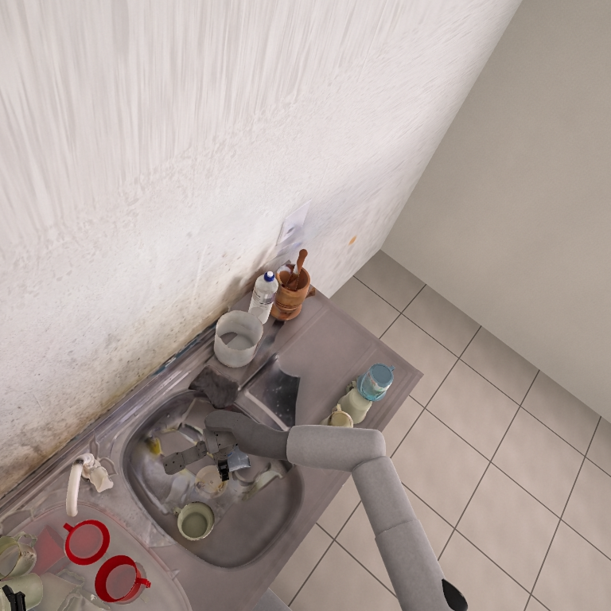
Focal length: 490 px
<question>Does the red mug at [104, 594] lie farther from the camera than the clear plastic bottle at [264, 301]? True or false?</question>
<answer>false</answer>
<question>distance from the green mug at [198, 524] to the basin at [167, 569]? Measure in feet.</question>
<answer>0.5</answer>
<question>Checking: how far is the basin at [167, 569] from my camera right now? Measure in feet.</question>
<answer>3.6</answer>
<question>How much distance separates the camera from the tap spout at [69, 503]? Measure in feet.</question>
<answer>3.1</answer>
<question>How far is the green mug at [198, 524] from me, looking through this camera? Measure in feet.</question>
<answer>4.1</answer>
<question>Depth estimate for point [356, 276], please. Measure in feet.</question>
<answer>9.4</answer>
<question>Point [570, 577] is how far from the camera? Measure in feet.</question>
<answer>7.2</answer>
